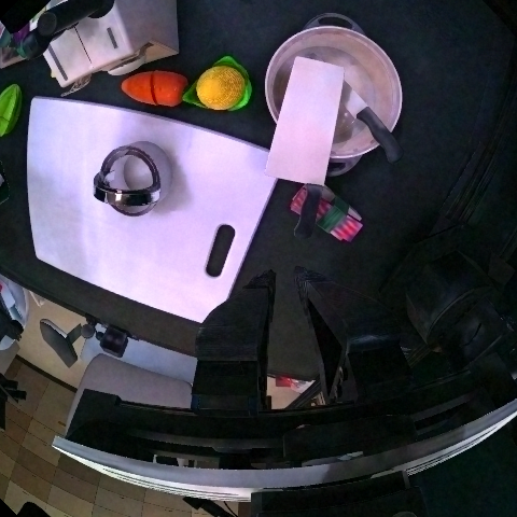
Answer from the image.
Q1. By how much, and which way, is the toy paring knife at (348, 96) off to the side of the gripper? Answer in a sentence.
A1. To line the gripper up with the toy paring knife at (348, 96), it needs to move 63 millimetres to the right.

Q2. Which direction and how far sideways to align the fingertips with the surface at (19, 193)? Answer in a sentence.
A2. To be in line with the surface at (19, 193), the fingertips should slide 412 millimetres to the left.

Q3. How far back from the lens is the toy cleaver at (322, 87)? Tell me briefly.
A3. The scene depth at the toy cleaver is 158 millimetres.

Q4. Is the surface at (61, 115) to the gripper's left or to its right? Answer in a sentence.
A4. To line up with the surface at (61, 115), the gripper must shift left.

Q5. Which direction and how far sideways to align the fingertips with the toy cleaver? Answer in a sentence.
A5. The left-right offset of the toy cleaver with respect to the end effector is 34 millimetres to the right.

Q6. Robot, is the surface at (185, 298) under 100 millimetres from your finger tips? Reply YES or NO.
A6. NO

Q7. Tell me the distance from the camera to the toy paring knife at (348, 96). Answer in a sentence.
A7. The distance between the camera and the toy paring knife at (348, 96) comes out to 177 millimetres.

